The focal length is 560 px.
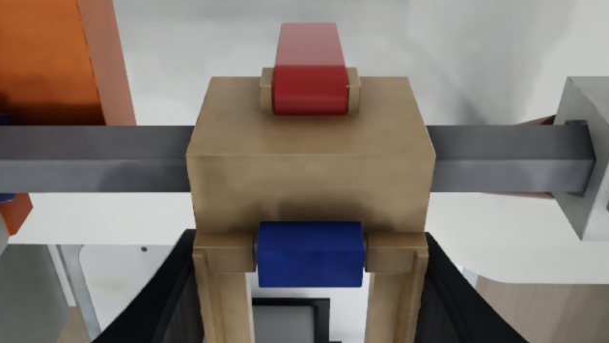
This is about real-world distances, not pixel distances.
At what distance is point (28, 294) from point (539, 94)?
3.589ft

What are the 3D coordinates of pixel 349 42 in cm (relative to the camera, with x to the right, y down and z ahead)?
(1.8, -5.2, 22.7)

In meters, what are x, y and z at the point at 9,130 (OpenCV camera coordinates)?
(-0.070, -0.010, 0.132)

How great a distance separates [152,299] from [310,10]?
0.144 m

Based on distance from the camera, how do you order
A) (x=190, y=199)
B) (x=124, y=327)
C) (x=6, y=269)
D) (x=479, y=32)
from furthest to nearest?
(x=6, y=269), (x=190, y=199), (x=479, y=32), (x=124, y=327)

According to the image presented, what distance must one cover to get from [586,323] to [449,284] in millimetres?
1505

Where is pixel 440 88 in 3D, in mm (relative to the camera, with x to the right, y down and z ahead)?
(58, -35, 238)

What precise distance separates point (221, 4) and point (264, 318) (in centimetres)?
51.8

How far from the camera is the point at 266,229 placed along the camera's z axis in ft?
0.390

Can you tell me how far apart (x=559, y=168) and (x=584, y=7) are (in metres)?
0.119

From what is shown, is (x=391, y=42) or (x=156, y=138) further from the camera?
(x=391, y=42)

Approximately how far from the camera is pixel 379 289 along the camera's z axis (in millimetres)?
133

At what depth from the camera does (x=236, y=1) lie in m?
0.218

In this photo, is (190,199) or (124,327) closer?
(124,327)

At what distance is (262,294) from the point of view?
688 mm

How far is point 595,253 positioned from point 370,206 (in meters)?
0.221

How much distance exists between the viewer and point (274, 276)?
11.7 cm

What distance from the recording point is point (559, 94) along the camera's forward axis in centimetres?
23.9

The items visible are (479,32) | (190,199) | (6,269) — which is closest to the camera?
(479,32)

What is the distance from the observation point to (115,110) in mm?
154

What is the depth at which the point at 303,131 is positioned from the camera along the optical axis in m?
0.119

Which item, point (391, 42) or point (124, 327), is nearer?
point (124, 327)

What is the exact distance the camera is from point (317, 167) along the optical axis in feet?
0.372
